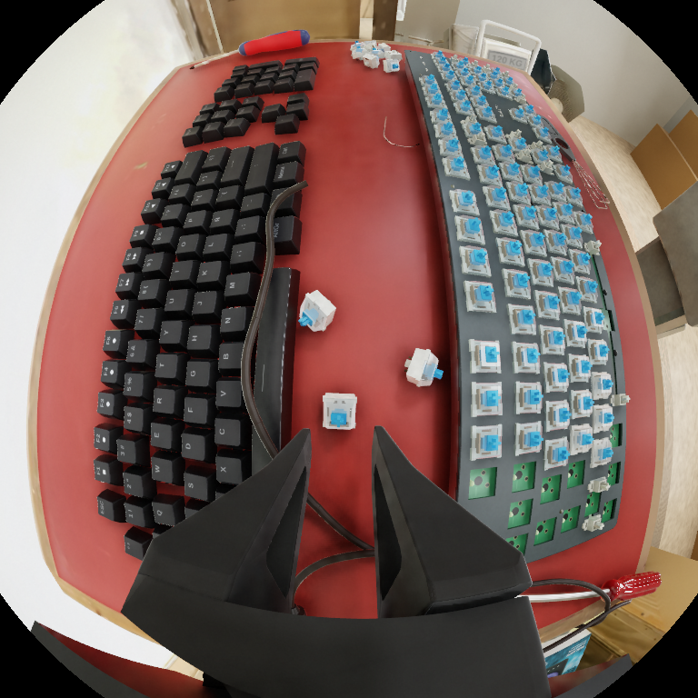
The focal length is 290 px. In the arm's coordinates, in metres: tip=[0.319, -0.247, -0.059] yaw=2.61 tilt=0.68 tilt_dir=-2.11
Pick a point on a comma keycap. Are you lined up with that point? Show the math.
Comma keycap: at (241, 262)
Going straight down, the gripper lands at: (342, 434)
Offset right in the image ≈ -0.058 m
Offset up in the image ≈ 0.084 m
Image right, in the arm's axes = (cos(yaw), sin(yaw)) = (cos(2.61), sin(2.61)) = (-0.862, 0.507)
Image up, in the arm's axes = (-sin(yaw), cos(yaw)) = (-0.507, -0.862)
Move = offset right × image right + offset up × image up = -0.058 × (-0.862, 0.507) + 0.084 × (-0.507, -0.862) = (0.007, -0.102) m
New position = tip + move = (0.319, -0.247) + (0.007, -0.102) = (0.326, -0.349) m
Length of the move = √(0.007² + (-0.102)²) = 0.102 m
Lined up (within 0.02 m)? 0.102 ≥ 0.02, so no
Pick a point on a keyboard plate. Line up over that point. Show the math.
Keyboard plate: at (518, 284)
Going straight down, the gripper lands at: (342, 434)
Offset right in the image ≈ 0.083 m
Offset up in the image ≈ 0.072 m
Image right, in the arm's axes = (cos(yaw), sin(yaw)) = (cos(2.61), sin(2.61)) = (-0.862, 0.507)
Image up, in the arm's axes = (-sin(yaw), cos(yaw)) = (-0.507, -0.862)
Move = offset right × image right + offset up × image up = 0.083 × (-0.862, 0.507) + 0.072 × (-0.507, -0.862) = (-0.108, -0.020) m
New position = tip + move = (0.319, -0.247) + (-0.108, -0.020) = (0.211, -0.267) m
Length of the move = √((-0.108)² + (-0.020)²) = 0.110 m
Lined up to begin with (within 0.02 m)? 0.110 ≥ 0.02, so no
